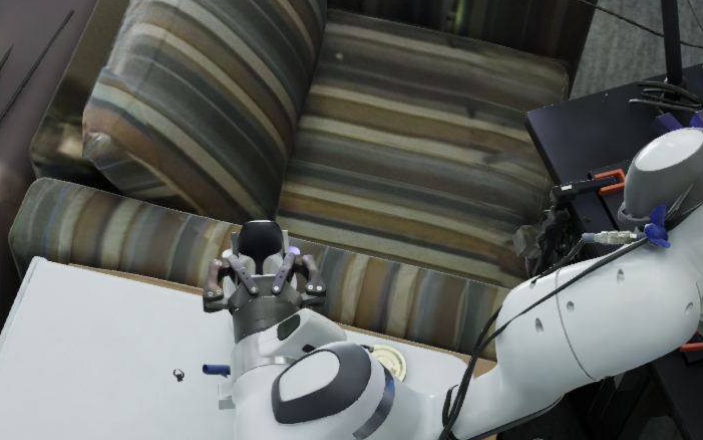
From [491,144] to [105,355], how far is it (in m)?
0.787

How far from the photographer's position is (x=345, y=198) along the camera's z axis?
2127mm

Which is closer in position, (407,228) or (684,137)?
(684,137)

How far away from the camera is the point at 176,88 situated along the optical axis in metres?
1.906

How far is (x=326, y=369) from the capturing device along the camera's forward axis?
4.297 feet

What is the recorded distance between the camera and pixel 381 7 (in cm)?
233.2

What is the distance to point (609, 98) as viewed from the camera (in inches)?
74.08

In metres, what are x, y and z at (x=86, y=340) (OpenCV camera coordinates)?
(-0.343, 0.156, 1.727)

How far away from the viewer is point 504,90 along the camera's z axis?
2258 mm

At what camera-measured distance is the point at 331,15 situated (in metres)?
2.334

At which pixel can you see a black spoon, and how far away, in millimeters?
(261, 246), 1576 millimeters

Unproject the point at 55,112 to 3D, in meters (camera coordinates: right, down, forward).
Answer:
(-0.450, -0.164, 2.028)

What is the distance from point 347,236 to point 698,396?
65.7cm

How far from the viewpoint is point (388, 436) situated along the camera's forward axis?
133.3 cm

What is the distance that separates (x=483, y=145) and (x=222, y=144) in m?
0.470

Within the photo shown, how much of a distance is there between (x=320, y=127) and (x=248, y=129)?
0.673 feet

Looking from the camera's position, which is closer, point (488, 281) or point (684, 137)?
point (684, 137)

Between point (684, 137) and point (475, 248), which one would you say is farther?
point (475, 248)
